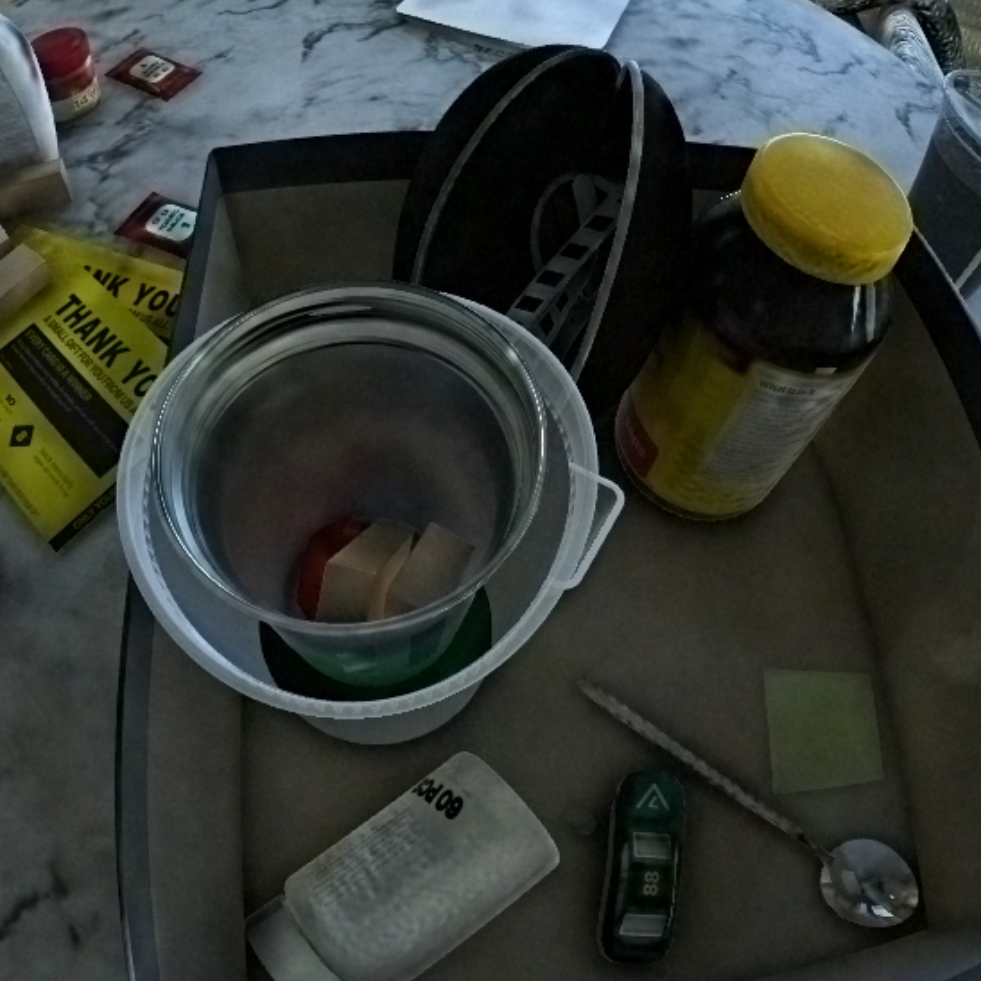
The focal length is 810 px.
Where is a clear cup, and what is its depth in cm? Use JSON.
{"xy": [243, 517], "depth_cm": 24.2}
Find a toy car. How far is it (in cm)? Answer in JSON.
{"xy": [632, 852], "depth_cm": 25.2}
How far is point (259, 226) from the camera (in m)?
0.31
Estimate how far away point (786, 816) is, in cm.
27.6
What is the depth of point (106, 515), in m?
0.32
